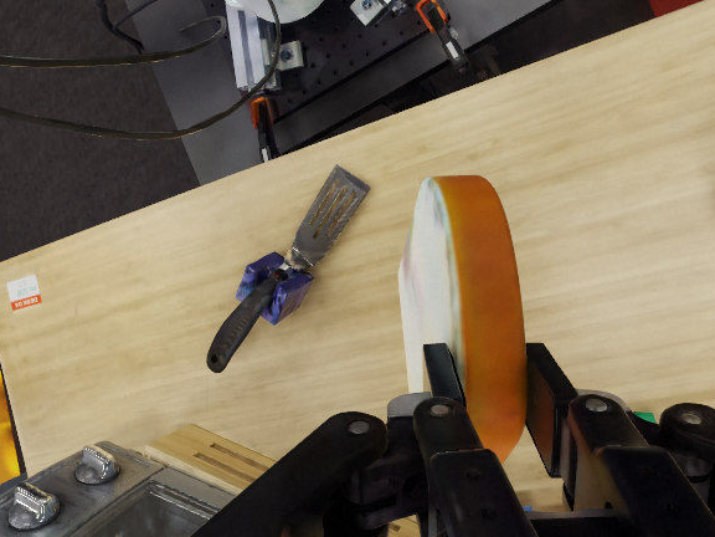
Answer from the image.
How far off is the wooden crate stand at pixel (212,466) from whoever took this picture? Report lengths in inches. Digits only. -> 22
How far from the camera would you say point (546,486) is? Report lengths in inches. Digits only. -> 19
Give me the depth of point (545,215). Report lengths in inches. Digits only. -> 18
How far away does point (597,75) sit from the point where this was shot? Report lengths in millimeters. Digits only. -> 443
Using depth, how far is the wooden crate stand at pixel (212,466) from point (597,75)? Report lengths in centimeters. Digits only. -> 50
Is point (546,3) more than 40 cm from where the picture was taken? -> Yes.
